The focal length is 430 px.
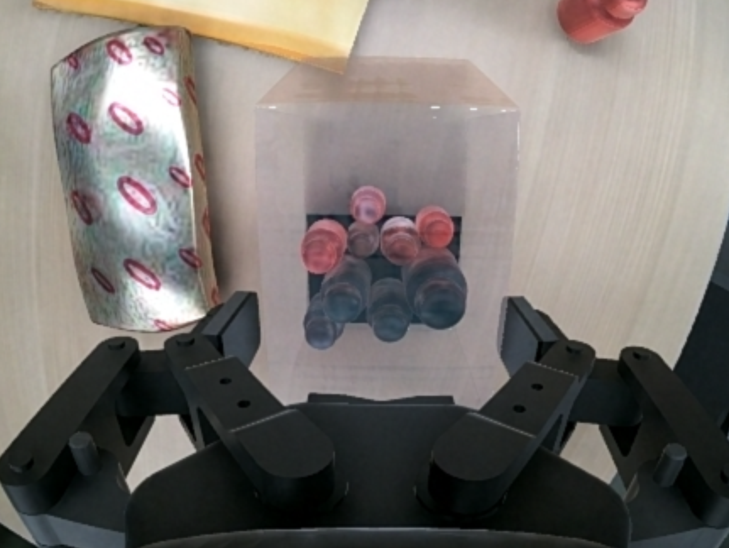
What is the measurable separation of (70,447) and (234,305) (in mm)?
74

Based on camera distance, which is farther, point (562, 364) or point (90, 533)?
point (562, 364)

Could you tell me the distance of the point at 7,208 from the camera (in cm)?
21.9

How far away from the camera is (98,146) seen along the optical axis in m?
0.17

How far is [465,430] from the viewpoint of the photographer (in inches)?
2.56

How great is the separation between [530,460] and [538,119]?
0.18 metres

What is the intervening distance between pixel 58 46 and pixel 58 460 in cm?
24.6

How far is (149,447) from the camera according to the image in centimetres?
27.0

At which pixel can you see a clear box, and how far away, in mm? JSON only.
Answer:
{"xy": [376, 205], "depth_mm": 126}

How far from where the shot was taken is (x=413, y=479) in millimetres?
66

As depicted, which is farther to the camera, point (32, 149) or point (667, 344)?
point (667, 344)

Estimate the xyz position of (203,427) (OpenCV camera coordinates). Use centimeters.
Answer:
(-3.5, 3.4, 8.6)

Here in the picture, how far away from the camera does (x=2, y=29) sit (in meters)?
0.18

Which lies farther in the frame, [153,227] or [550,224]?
[550,224]

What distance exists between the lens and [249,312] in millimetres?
139

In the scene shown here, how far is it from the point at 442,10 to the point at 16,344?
0.36m

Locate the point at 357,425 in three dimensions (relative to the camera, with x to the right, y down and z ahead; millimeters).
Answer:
(-1, 29, 79)

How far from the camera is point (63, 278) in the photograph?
0.759 ft
